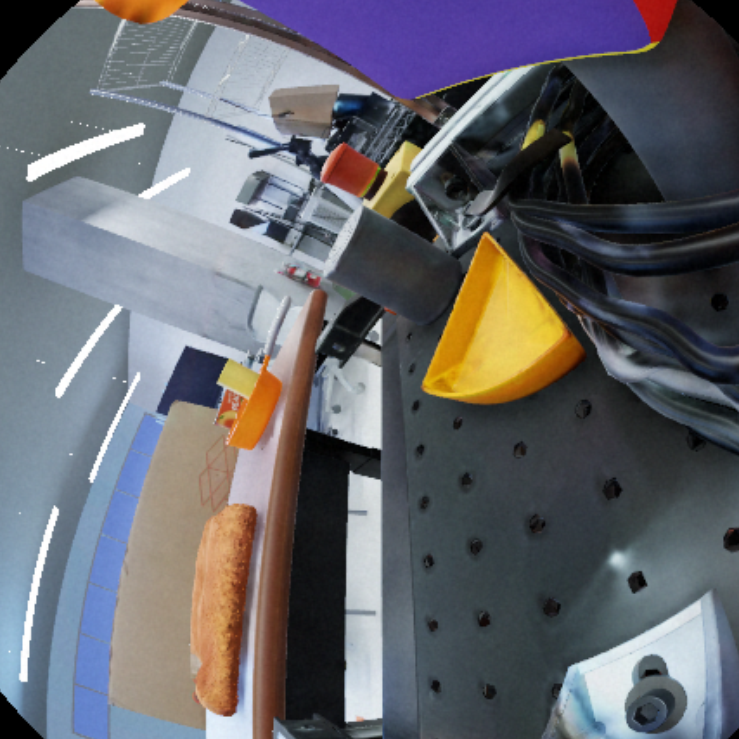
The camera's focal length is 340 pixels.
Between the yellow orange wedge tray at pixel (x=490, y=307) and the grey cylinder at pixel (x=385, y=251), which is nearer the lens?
the yellow orange wedge tray
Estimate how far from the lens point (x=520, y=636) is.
6.7cm
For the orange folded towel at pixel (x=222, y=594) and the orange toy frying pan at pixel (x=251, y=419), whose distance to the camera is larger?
the orange toy frying pan
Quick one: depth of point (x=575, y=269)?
7.4cm
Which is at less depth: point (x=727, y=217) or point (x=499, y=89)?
point (x=727, y=217)
